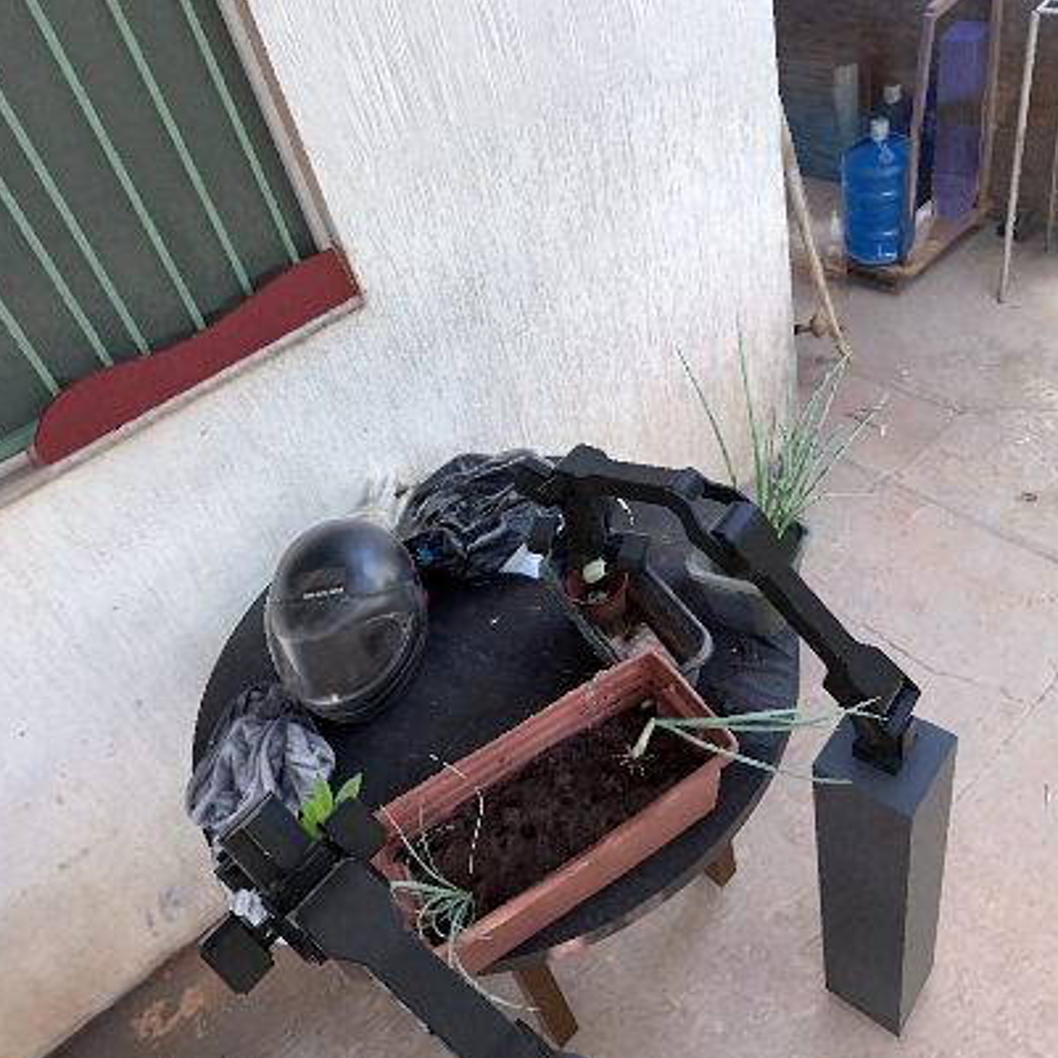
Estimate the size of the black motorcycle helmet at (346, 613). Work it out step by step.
Real size ≈ 30.8 cm
Endpoints: (336, 719), (356, 517)
Apparent size = √((356 - 336)² + (719 - 517)²) = 203 px
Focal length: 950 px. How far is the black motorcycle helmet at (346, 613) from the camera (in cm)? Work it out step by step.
Depth = focal length × real size / apparent size = 950 × 30.8 / 203 = 144.1 cm
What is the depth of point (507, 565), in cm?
161.6
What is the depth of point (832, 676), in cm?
118.6
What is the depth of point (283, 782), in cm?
136.6
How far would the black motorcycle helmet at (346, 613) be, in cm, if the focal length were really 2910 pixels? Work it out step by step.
Depth = focal length × real size / apparent size = 2910 × 30.8 / 203 = 441.5 cm
